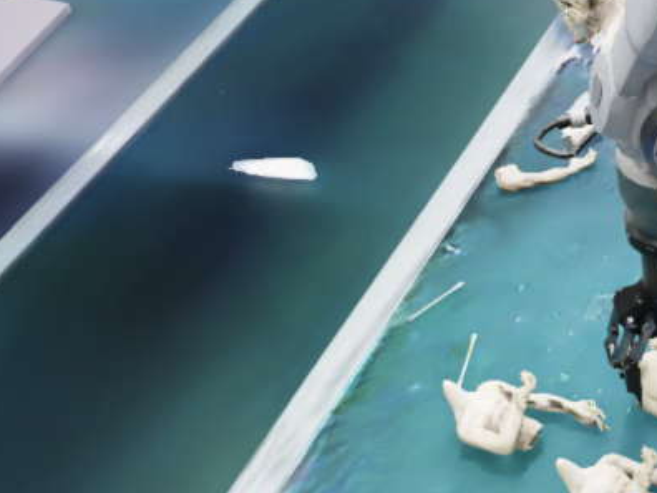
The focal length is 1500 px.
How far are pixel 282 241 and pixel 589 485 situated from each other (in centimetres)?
48.5

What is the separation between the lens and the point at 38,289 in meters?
1.493

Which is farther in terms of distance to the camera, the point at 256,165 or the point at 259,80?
the point at 259,80

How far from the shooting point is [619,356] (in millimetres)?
1107

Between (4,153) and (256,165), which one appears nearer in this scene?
(256,165)

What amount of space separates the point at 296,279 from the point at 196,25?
1.741 ft

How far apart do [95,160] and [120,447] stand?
0.449 metres

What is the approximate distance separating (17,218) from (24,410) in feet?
0.976

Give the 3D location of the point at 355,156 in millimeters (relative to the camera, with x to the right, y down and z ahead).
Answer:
(29, -93, 1566)

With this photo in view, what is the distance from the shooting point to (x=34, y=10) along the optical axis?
1931mm

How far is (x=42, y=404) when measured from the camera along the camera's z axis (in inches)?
53.31

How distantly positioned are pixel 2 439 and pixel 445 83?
625mm

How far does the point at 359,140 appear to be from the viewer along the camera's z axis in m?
1.589

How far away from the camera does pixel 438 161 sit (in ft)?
5.017

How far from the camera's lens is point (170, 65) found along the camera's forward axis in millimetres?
1778

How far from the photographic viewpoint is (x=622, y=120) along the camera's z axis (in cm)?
94.8

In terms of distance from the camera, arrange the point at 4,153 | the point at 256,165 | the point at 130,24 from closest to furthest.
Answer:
the point at 256,165 < the point at 4,153 < the point at 130,24

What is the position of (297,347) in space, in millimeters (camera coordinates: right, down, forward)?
(-27, 91, 1344)

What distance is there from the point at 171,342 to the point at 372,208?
0.815ft

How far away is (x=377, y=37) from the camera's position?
5.747 ft

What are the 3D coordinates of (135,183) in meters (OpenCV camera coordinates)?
(-0.204, -0.066, 1.609)

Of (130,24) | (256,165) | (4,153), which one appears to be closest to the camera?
(256,165)
